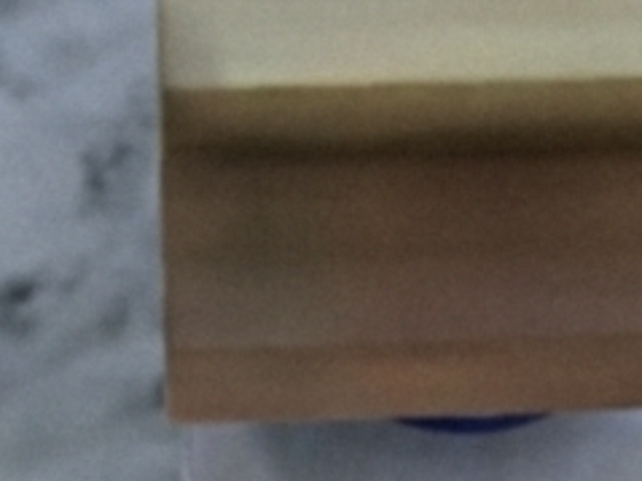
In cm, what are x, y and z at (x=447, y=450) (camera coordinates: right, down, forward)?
(1.4, 2.3, 23.3)

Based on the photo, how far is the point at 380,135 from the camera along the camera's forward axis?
21.2cm

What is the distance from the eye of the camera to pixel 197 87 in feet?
0.667

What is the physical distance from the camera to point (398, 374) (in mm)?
203

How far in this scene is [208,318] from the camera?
0.655 feet

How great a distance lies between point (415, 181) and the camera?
8.27 inches

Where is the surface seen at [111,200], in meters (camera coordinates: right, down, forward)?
(-0.039, -0.008, 0.387)

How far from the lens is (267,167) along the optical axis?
0.210 m

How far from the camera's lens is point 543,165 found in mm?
212

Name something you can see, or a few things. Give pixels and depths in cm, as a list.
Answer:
- wooden block (347, 65): 20.6 cm

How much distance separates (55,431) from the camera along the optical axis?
1.180 ft
